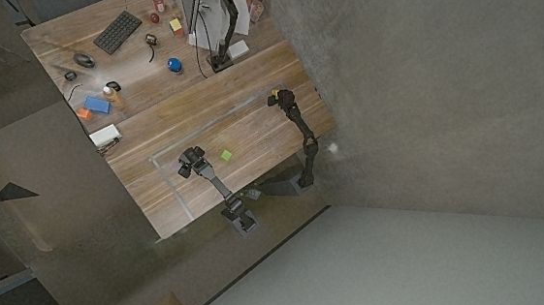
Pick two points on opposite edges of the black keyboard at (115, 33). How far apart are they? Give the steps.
Real span ≈ 28.8 cm
Opposite edges: (101, 48), (134, 16)
Apparent span = sqrt((134 - 101)^2 + (48 - 16)^2) = 46 px
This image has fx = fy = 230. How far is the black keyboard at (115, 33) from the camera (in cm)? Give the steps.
Depth = focal length * real span / apparent span = 230 * 28.8 / 46 = 144.0 cm
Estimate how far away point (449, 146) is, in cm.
118.1
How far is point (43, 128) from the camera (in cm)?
198.8
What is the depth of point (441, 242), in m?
1.24
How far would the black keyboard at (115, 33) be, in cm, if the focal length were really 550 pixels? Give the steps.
Depth = focal length * real span / apparent span = 550 * 28.8 / 46 = 344.3 cm
